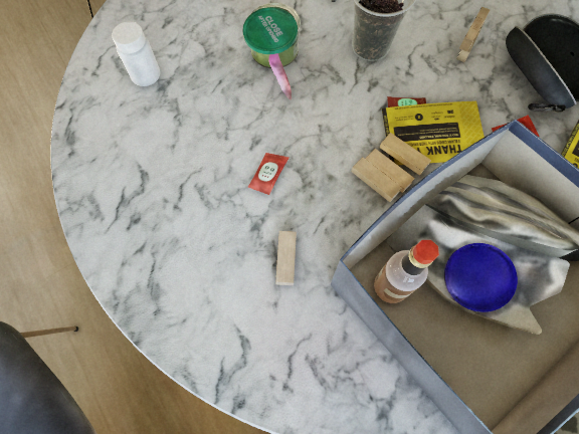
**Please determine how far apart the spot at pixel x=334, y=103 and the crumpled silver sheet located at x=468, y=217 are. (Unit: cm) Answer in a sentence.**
Taking depth into account, the spot at pixel x=334, y=103 and the crumpled silver sheet located at x=468, y=217 are 29.0 cm apart.

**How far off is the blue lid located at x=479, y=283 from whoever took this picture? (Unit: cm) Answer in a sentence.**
Seen from the camera, the blue lid located at x=479, y=283 lies at a depth of 57.5 cm.

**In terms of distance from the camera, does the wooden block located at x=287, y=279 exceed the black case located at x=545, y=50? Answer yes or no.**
no

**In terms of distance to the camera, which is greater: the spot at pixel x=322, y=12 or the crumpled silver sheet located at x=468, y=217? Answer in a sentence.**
Comparing the spot at pixel x=322, y=12 with the crumpled silver sheet located at x=468, y=217, the object at greater depth is the spot at pixel x=322, y=12.

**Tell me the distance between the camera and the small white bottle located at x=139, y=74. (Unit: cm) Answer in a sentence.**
The camera is separated from the small white bottle located at x=139, y=74 by 72.1 cm.

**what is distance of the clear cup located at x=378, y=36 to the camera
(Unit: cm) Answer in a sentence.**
The estimated depth of the clear cup located at x=378, y=36 from the camera is 70.8 cm.

